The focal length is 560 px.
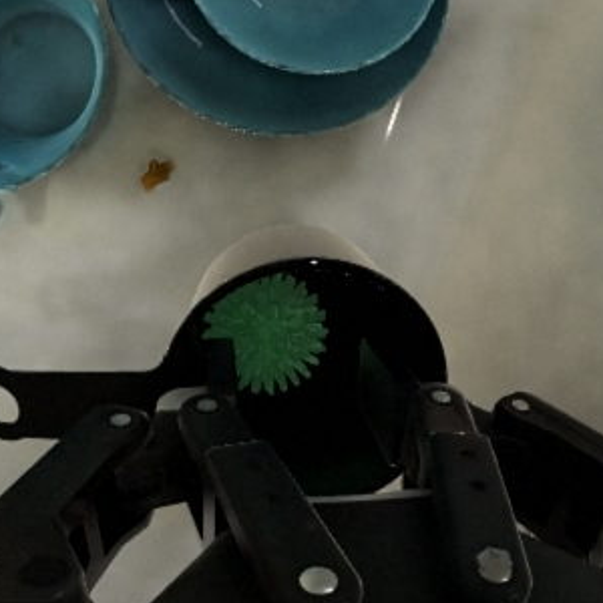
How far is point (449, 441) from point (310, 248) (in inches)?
2.75

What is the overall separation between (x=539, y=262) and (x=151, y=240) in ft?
0.595

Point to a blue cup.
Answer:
(25, 25)

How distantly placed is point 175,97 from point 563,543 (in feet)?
0.659

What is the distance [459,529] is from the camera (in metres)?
0.078

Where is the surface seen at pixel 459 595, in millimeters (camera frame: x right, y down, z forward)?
(23, 40, 68)

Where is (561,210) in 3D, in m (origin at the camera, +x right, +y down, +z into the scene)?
(0.097, -0.032, 0.192)

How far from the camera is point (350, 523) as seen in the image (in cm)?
8.8

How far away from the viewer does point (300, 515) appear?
80mm

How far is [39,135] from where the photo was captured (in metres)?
0.246

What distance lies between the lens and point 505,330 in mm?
208

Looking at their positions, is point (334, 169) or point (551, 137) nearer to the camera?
point (551, 137)

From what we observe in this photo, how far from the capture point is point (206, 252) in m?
0.280

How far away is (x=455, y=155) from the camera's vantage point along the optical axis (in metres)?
0.261

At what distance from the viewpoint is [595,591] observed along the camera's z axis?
0.236ft

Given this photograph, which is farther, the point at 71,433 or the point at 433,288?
the point at 433,288

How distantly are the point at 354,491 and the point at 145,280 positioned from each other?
16.7cm
